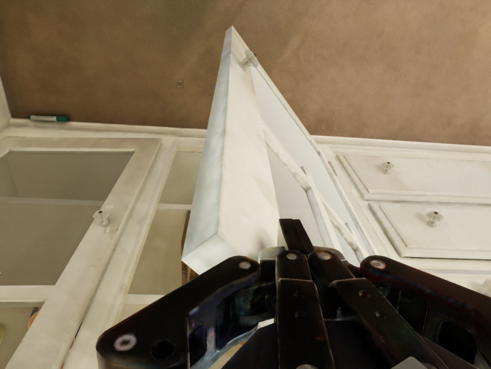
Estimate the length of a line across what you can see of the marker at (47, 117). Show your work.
Real span ≈ 12.7 cm
Endpoints: (28, 117), (68, 119)
Span in the image = √((68 − 28)² + (119 − 117)²) = 40 px
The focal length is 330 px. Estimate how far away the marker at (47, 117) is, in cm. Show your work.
Distance = focal length × real span / span in the image = 330 × 12.7 / 40 = 104.8 cm
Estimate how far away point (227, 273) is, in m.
0.112
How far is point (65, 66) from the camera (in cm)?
102.7
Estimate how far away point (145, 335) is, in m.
0.084
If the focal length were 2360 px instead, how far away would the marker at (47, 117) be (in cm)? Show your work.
Distance = focal length × real span / span in the image = 2360 × 12.7 / 40 = 749.3 cm
